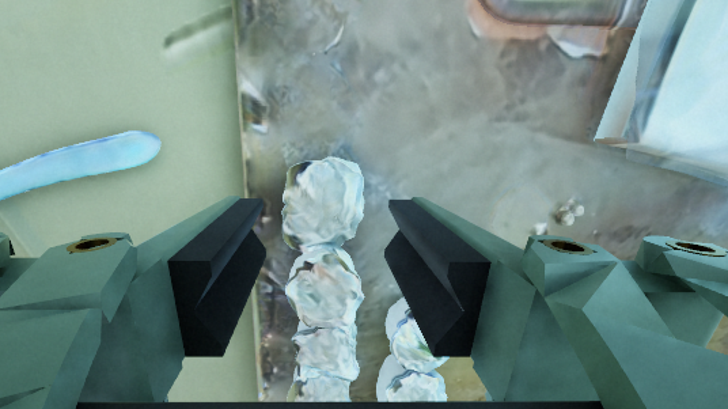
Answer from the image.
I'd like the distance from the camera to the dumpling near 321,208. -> approximately 116 millimetres
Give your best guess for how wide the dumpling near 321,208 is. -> approximately 33 millimetres
